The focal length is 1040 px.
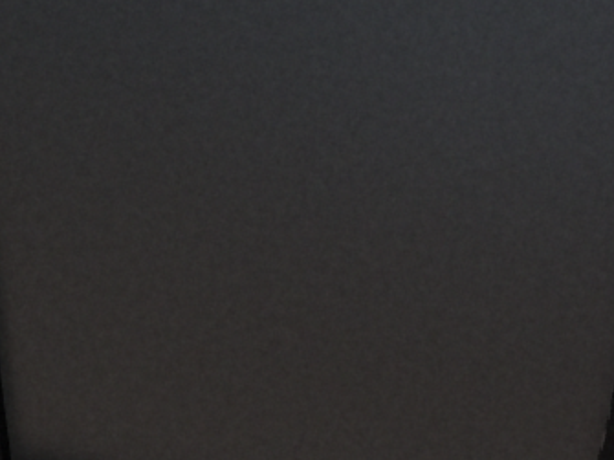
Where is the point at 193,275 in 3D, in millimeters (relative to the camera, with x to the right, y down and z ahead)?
(-264, 105, 2416)

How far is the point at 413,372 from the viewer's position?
239.0 cm

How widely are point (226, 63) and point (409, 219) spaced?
503 mm

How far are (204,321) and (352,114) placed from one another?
678 mm

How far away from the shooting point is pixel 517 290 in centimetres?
220.7

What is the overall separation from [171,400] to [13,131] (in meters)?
0.78

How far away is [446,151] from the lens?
2.09m

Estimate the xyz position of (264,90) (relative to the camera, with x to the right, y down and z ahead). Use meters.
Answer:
(-0.087, -0.287, 2.124)

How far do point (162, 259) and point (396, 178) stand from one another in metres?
0.61

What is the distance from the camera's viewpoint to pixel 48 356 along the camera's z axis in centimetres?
267.0

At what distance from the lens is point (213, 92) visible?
2.16 metres

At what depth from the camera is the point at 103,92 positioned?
2228 mm

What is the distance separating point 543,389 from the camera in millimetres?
2318

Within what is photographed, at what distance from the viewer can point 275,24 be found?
2.04 m

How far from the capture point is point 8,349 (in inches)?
106.12

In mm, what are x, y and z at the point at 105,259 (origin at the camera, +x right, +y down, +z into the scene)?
(-477, 69, 2460)
